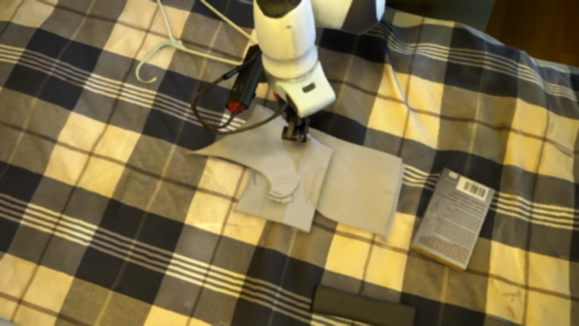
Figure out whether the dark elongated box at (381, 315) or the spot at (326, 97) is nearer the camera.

The spot at (326, 97)

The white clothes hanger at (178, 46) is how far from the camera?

About 1.113 metres

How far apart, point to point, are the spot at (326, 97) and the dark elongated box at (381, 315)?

About 0.411 metres

